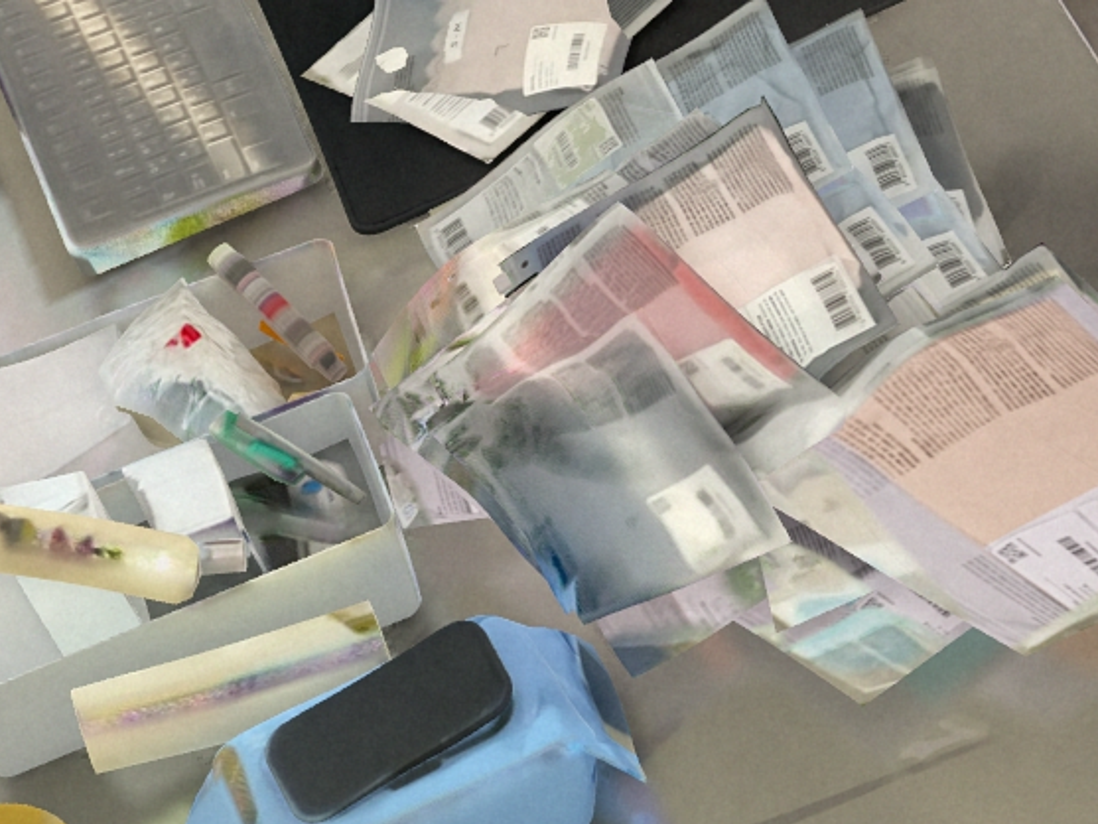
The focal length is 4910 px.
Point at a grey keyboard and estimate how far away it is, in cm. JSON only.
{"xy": [162, 79], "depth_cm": 294.0}
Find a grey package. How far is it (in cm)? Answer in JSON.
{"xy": [474, 137], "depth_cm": 283.0}
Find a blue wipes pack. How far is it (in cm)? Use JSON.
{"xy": [481, 769], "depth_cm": 243.8}
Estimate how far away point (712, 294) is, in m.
2.583
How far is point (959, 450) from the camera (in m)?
2.491
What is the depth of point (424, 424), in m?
2.626
